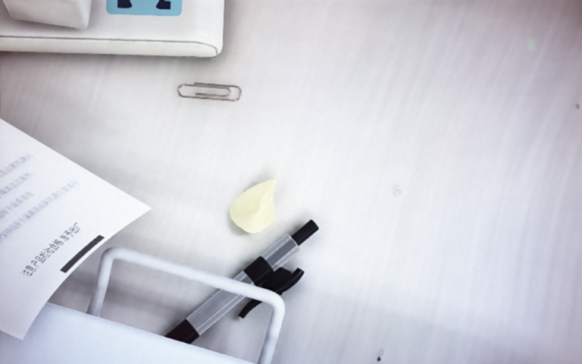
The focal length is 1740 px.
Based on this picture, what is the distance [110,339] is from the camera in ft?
2.45

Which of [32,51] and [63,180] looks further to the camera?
[32,51]

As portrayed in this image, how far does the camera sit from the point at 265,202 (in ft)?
2.68

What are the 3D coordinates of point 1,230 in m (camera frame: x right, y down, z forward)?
(-0.124, 0.021, 0.746)

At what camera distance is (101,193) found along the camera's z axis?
0.77m

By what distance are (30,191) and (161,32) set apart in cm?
10.1

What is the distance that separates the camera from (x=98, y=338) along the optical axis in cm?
74.8

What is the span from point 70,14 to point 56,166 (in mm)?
69

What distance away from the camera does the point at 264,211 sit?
2.679ft

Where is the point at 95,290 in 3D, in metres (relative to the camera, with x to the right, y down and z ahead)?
(-0.087, 0.048, 0.774)

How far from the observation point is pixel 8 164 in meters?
0.77

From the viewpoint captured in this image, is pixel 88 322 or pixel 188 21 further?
pixel 188 21

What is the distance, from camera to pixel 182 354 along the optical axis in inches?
29.41

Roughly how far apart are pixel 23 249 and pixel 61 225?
2.2 centimetres

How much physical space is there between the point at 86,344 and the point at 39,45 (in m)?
0.15

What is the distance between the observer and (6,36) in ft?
2.65
